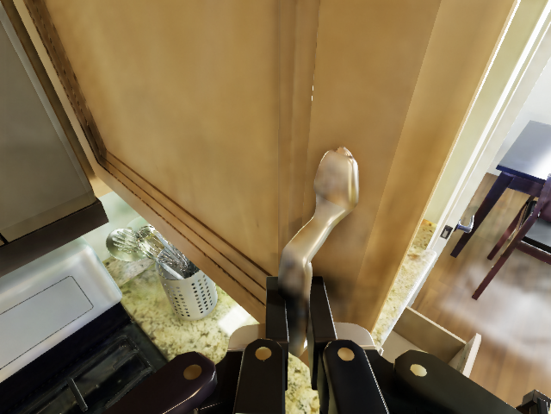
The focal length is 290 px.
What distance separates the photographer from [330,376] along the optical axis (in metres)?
0.074

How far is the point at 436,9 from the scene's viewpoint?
5.5 cm

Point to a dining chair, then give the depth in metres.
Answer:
(535, 225), 1.560 metres

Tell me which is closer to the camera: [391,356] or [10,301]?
[10,301]

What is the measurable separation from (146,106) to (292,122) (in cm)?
12.7

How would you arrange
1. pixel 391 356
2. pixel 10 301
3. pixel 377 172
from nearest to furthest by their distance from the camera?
pixel 377 172, pixel 10 301, pixel 391 356

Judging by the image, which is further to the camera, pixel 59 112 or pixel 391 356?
pixel 391 356

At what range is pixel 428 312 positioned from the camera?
175.2 centimetres

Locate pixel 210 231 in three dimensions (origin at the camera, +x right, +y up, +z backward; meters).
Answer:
(-0.047, -0.018, -0.208)

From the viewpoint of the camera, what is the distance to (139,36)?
0.493 feet

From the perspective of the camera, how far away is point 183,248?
0.802 feet

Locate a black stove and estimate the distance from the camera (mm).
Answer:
[71, 384], 613 mm

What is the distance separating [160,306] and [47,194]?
61.8 centimetres

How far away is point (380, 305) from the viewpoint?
0.116 meters

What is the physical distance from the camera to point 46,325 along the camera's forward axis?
55.2 cm

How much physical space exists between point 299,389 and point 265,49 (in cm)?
69.6

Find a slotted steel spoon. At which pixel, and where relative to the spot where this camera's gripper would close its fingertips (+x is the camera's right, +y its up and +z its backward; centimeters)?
(109, 246), offset (-34.9, -4.2, -47.1)

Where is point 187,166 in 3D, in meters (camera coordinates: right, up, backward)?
(-0.057, 0.026, -0.186)

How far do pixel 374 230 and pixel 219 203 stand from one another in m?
0.111

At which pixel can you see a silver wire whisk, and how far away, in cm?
(185, 261), 69.7 cm

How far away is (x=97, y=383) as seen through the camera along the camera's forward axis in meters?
0.656

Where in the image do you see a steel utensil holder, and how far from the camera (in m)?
(197, 310), 0.717 m
